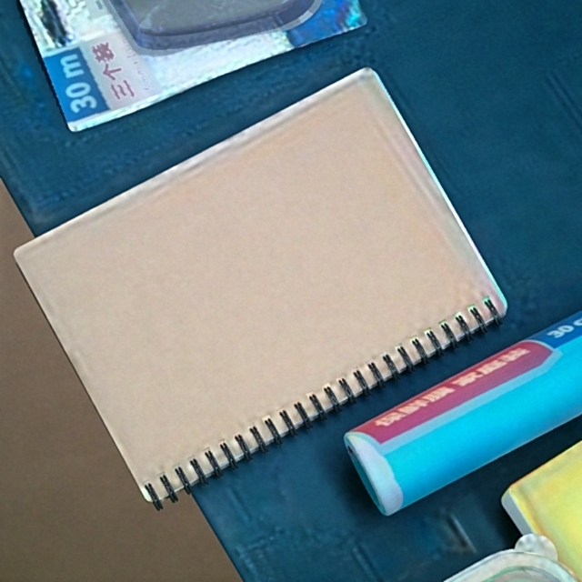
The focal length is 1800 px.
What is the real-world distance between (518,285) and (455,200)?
5.6cm

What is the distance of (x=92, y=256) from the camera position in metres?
0.92

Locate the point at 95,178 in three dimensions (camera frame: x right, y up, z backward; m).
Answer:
(-0.103, 0.059, -0.946)

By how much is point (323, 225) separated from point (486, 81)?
0.12 meters

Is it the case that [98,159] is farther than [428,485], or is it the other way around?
[98,159]

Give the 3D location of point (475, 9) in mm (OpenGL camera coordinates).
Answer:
(99, 152, -968)

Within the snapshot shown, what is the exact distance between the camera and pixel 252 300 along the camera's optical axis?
0.92 metres

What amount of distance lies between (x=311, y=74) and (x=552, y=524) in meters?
0.27

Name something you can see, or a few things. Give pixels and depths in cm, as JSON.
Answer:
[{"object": "brown spiral notebook", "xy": [149, 313], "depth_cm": 91.5}]

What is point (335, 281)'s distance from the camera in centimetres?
91.9

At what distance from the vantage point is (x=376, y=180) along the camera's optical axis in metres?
0.93

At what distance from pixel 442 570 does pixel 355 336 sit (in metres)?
0.12

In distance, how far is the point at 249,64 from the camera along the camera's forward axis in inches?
37.63

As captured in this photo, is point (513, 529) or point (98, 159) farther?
point (98, 159)

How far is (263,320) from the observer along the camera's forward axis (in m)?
0.91

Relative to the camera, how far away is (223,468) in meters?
0.90

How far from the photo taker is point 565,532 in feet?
2.81

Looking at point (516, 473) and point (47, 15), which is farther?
point (47, 15)
